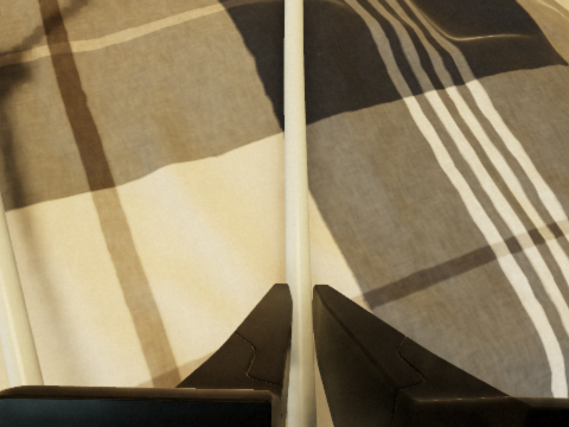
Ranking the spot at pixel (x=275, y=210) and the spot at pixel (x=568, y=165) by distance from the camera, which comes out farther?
spot at pixel (x=568, y=165)
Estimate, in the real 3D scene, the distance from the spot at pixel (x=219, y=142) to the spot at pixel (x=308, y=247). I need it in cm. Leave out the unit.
7.1
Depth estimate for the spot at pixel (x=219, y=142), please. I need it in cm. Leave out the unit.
15.7
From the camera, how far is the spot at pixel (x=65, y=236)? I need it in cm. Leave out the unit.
13.0
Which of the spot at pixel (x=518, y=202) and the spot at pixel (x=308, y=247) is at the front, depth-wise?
spot at pixel (x=308, y=247)
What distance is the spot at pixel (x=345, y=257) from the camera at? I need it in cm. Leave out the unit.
14.7
